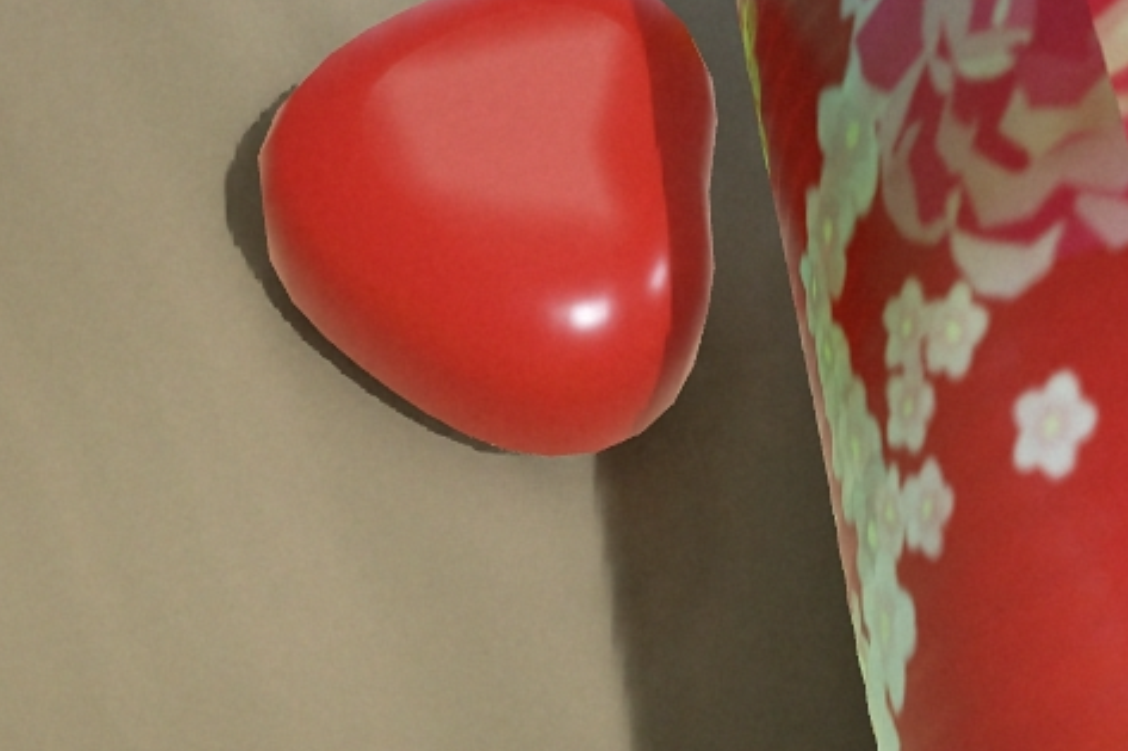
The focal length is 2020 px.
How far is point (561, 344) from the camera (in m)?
0.190
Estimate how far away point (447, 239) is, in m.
0.192
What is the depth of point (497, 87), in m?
0.200
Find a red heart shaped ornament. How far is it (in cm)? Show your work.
Position in the image: (435, 234)
Endpoints: (262, 207), (710, 214)
Span in the image = sqrt((710 - 262)**2 + (214 - 207)**2) = 448 px
True span ~ 4.4 cm
Distance = focal length * true span / span in the image = 2020 * 4.4 / 448 = 19.8 cm
